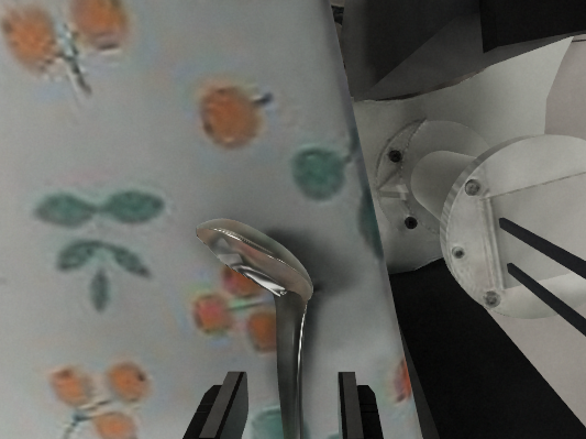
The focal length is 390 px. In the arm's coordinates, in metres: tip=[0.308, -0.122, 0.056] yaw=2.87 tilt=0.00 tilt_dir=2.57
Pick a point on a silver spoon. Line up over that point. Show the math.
Silver spoon: pixel (251, 262)
Spot straight below the gripper: (296, 366)
Gap right in the picture ≈ -0.019 m
Gap up in the picture ≈ 0.049 m
Picture right, in the arm's axes = (cos(yaw), sin(yaw)) = (cos(2.87), sin(2.87)) = (-0.963, 0.268)
Picture up, in the arm's axes = (-sin(yaw), cos(yaw)) = (-0.268, -0.963)
Move = gap right * picture right + gap up * picture up = -0.019 * (-0.963, 0.268) + 0.049 * (-0.268, -0.963) = (0.005, -0.052) m
Goal = tip + move = (0.308, -0.122) + (0.005, -0.052) = (0.313, -0.174) m
Distance to move = sqrt(0.005^2 + (-0.052)^2) = 0.052 m
Lined up already (within 0.02 m)? 0.052 >= 0.02, so no
